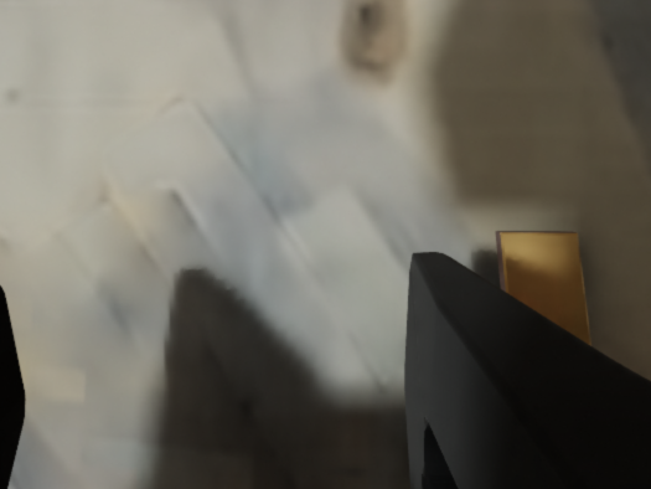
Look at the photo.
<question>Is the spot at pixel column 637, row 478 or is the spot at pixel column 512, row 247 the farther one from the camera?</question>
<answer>The spot at pixel column 512, row 247.</answer>
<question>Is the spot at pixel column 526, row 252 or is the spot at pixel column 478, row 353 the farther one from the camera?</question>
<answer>The spot at pixel column 526, row 252.</answer>
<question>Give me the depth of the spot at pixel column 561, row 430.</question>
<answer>~0.036 m.</answer>
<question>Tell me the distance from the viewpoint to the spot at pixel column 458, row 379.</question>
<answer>~0.051 m.</answer>
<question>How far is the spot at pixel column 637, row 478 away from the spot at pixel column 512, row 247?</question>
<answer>~0.085 m.</answer>
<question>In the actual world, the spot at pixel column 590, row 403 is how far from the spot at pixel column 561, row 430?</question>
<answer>~0.004 m.</answer>
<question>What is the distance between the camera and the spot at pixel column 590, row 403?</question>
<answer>~0.038 m.</answer>
